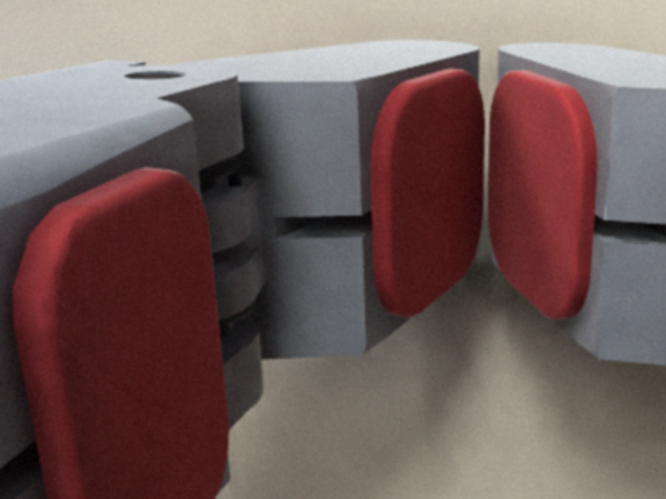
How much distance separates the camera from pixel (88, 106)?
About 0.076 metres.

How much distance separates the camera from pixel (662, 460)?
About 0.132 metres.

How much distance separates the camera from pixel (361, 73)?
About 0.104 metres.

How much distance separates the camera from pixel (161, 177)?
About 0.066 metres.

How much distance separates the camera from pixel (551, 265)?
About 0.108 metres.

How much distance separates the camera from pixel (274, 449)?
About 0.143 metres.

